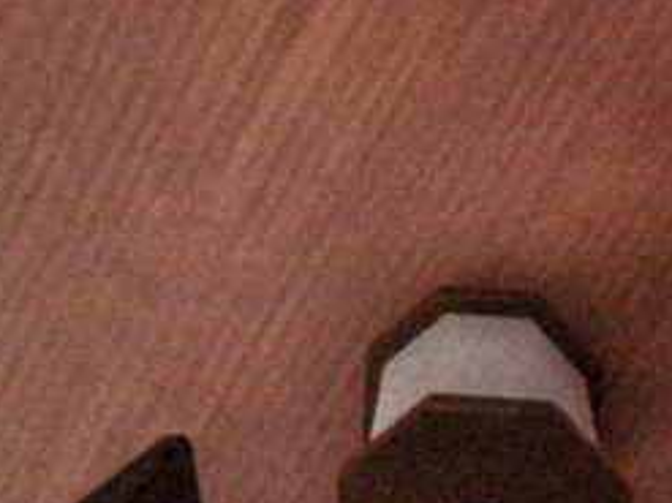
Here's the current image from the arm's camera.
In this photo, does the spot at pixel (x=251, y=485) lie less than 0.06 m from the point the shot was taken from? No.
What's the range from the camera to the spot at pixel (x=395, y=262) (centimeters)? Around 14.0 cm.
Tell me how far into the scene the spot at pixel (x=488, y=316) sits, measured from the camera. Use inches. Around 5.4 in.
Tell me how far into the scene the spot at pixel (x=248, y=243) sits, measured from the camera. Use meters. Around 0.141 m.
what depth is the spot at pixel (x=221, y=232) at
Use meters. Around 0.141 m.
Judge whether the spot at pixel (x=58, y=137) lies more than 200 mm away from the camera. No.
